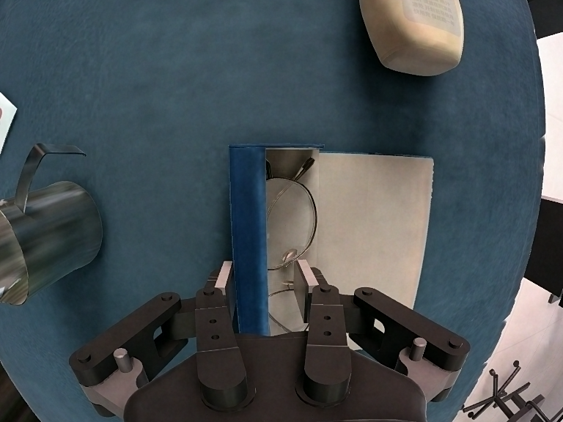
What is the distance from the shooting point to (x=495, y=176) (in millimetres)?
173

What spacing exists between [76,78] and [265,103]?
0.148 meters

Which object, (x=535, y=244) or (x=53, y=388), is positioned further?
(x=535, y=244)

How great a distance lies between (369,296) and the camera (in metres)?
0.106

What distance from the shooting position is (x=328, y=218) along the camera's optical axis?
167 millimetres

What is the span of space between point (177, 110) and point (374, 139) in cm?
12.9

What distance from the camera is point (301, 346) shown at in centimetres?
7.7

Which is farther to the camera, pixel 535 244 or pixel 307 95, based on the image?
pixel 535 244

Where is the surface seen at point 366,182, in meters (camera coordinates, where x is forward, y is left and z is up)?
(0.164, -0.055, 0.019)

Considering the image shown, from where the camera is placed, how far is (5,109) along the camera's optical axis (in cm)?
12.8

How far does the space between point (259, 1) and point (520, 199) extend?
0.282 metres

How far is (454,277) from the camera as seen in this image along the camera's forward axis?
18.9 centimetres

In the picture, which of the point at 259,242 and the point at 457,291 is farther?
the point at 457,291

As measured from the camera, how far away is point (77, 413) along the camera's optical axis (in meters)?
0.209

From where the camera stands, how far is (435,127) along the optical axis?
162mm

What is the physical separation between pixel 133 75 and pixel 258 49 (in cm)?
8.6

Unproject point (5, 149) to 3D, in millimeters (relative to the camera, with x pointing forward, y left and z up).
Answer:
(139, 251, 56)
